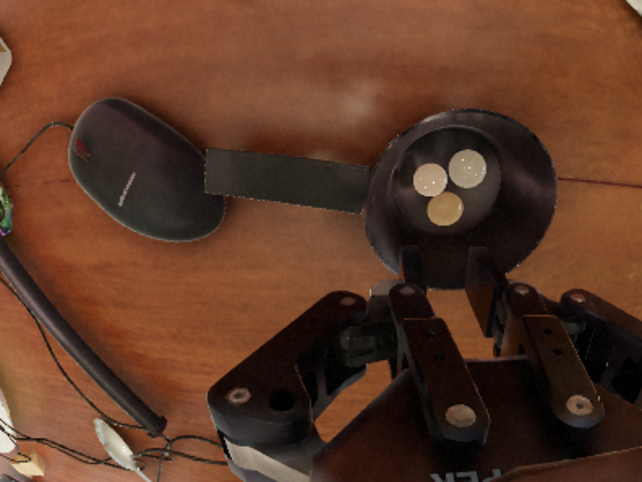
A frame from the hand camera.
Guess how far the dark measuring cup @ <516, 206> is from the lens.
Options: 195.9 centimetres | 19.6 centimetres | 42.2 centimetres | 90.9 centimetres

19.6 centimetres

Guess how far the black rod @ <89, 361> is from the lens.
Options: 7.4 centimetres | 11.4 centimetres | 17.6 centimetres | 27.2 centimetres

27.2 centimetres

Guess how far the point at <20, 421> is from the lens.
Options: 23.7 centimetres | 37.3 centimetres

37.3 centimetres

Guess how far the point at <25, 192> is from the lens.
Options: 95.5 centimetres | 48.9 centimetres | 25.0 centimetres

25.0 centimetres

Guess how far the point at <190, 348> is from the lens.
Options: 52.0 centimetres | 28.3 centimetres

28.3 centimetres

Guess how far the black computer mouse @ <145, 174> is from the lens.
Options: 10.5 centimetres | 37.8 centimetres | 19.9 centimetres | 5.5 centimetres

19.9 centimetres

